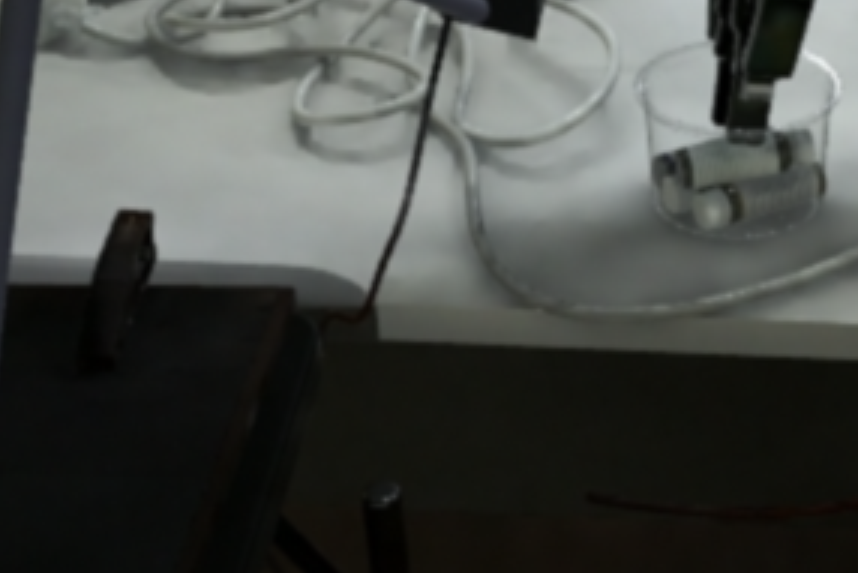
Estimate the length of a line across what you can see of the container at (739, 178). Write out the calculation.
Real span ≈ 10.1 cm
Edges: (648, 134), (824, 150)
Apparent span = √((824 − 648)² + (150 − 134)²) = 177 px
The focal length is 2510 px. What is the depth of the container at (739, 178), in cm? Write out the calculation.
Depth = focal length × real span ÷ apparent span = 2510 × 10.1 ÷ 177 = 143.2 cm
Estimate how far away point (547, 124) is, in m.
1.551
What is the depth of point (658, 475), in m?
2.366
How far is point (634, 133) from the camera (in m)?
1.542
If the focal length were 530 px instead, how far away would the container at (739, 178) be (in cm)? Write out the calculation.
Depth = focal length × real span ÷ apparent span = 530 × 10.1 ÷ 177 = 30.2 cm
